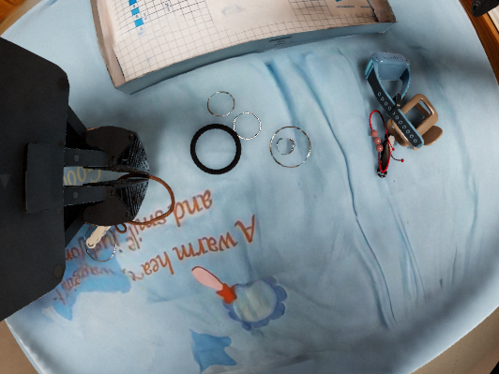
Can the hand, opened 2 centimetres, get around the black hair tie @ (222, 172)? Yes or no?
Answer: No
